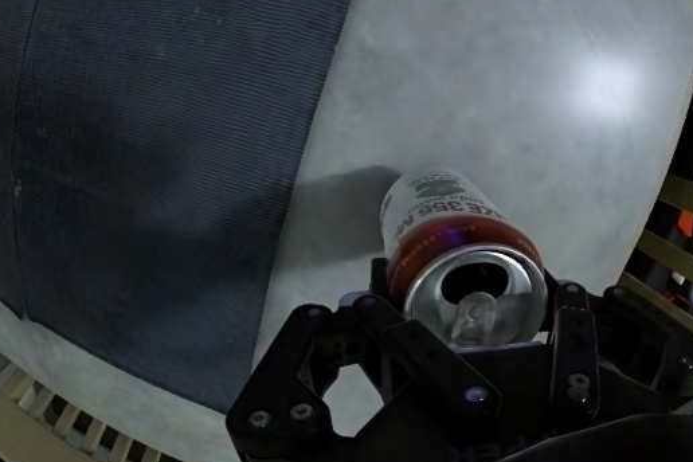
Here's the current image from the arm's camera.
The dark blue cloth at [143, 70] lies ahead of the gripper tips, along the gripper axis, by 10.8 cm.
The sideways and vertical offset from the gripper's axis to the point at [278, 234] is 11.3 cm to the left and 2.0 cm down.
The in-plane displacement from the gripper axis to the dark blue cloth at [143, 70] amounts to 22.6 cm to the left and 12.0 cm up.
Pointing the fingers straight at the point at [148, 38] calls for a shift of 22.0 cm to the left and 14.6 cm up.
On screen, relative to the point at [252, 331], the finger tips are higher.
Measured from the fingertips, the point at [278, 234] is 15.6 cm away.
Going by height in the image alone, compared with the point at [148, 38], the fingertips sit lower.
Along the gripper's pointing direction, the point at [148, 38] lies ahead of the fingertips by 10.8 cm.
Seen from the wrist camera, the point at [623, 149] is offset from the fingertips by 17.4 cm to the right.
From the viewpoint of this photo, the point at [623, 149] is 26.3 cm away.
